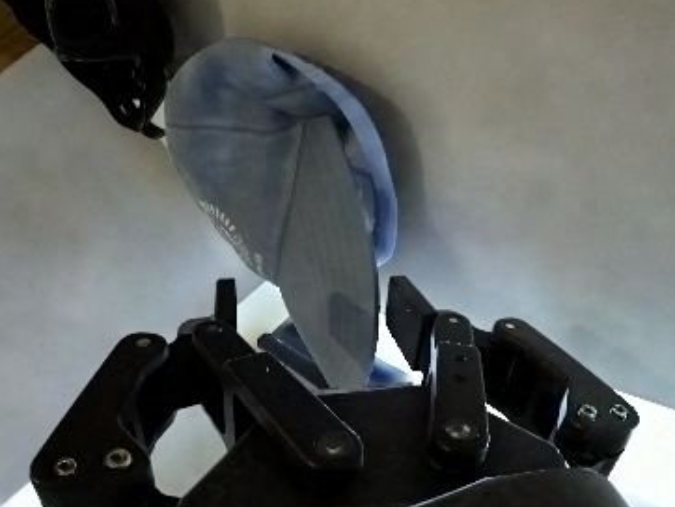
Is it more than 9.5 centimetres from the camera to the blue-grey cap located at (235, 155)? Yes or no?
Yes.

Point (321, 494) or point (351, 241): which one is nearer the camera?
Point (321, 494).

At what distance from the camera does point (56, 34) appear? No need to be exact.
~22 centimetres.

